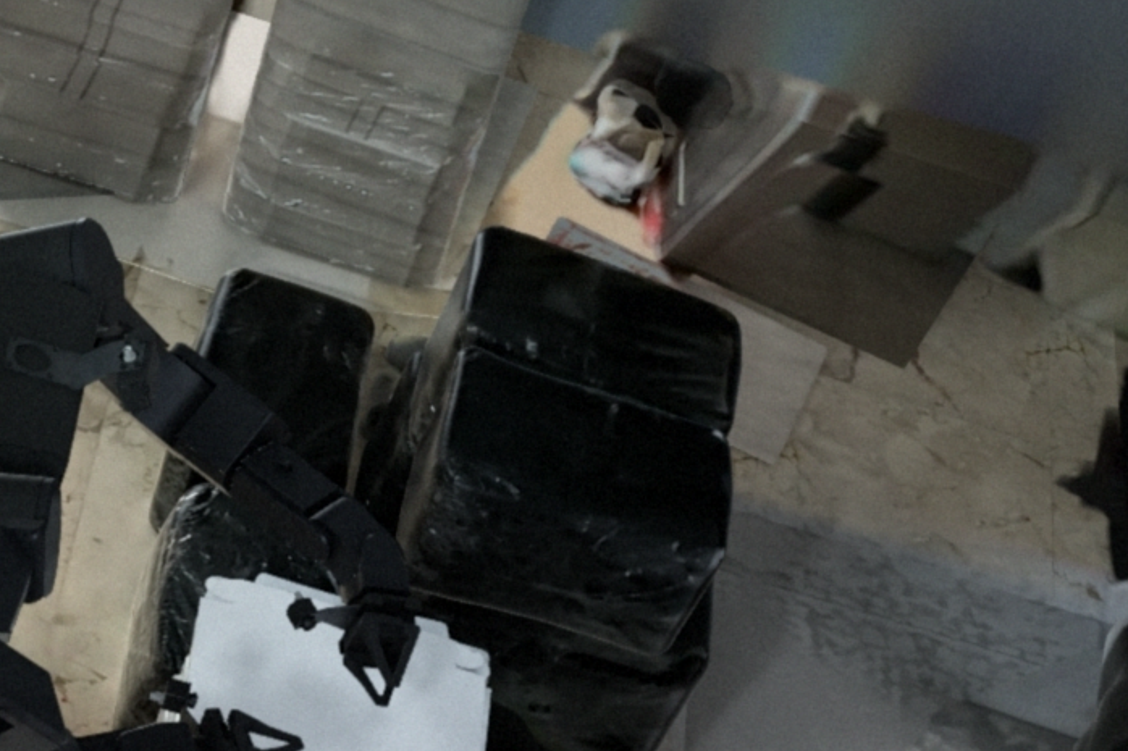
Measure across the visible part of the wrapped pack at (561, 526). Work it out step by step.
Physical size ≈ 30.4 cm
Edges: (530, 618), (607, 394)
Size in pixels = √((607 - 530)² + (618 - 394)²) = 237 px
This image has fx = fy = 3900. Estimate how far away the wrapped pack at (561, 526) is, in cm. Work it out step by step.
Depth = focal length × physical size / size in pixels = 3900 × 30.4 / 237 = 500.3 cm
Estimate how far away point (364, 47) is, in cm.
576.8
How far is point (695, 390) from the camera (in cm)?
509.2
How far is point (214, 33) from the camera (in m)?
5.761
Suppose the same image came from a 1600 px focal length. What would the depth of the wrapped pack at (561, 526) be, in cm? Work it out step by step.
Depth = focal length × physical size / size in pixels = 1600 × 30.4 / 237 = 205.2 cm
